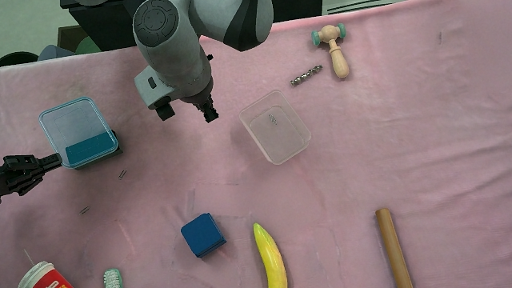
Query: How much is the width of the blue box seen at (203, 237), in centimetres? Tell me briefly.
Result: Best guess: 6.7 cm.
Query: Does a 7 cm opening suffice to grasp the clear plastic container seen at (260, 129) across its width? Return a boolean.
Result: false
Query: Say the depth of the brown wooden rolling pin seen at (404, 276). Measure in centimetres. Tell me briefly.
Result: Around 94.9 cm.
